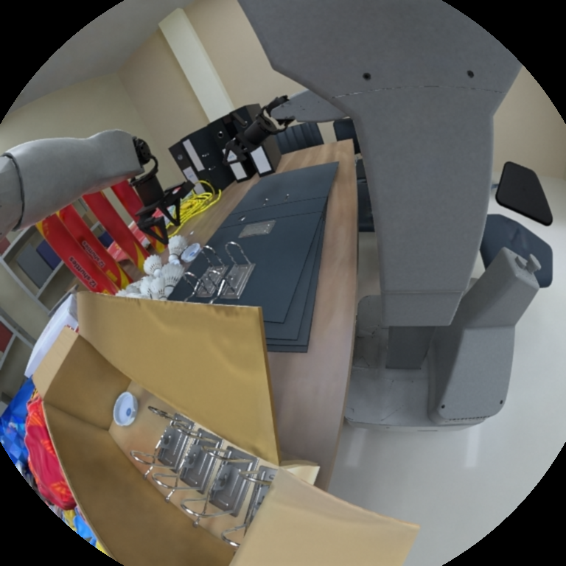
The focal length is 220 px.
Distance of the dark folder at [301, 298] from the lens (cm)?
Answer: Roughly 31.5 centimeters.
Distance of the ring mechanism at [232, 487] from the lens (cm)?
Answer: Roughly 16.5 centimeters.
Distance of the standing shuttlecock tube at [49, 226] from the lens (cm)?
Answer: Roughly 29.8 centimeters.
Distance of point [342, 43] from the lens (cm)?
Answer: Roughly 11.0 centimeters.
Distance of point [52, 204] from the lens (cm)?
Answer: Roughly 14.9 centimeters.
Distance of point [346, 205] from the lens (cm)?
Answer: Roughly 45.8 centimeters.
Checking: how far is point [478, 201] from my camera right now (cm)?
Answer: Roughly 17.5 centimeters.
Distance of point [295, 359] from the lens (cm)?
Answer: Roughly 26.3 centimeters.
